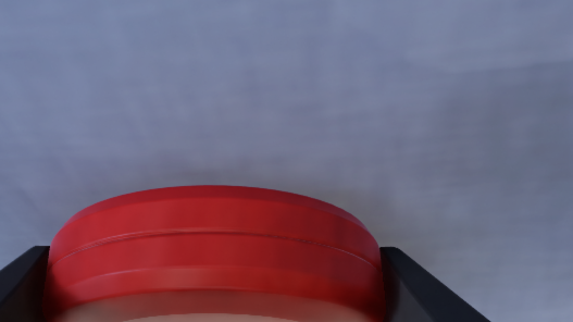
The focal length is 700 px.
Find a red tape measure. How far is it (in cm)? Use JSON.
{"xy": [229, 293], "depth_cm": 8.6}
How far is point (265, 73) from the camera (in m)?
0.081
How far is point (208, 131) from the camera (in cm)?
9.0
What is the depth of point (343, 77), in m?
0.082
